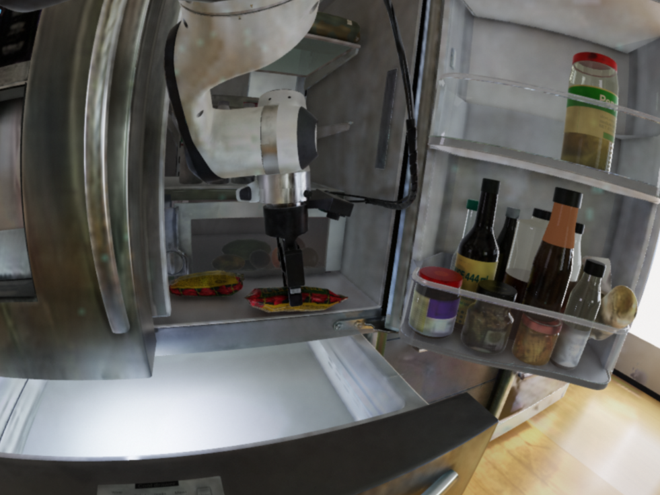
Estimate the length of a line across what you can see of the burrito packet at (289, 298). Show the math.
Actual span ≈ 18.1 cm
Edge pixels: (246, 300), (347, 297)
Span in the image = √((347 − 246)² + (300 − 297)²) = 101 px
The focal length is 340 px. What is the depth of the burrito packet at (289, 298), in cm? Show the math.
Depth = focal length × actual span / span in the image = 340 × 18.1 / 101 = 60.9 cm
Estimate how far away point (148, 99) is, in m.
0.360
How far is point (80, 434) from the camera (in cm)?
41.3
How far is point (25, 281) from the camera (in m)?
0.307
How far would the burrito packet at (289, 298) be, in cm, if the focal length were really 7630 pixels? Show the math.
Depth = focal length × actual span / span in the image = 7630 × 18.1 / 101 = 1367.4 cm
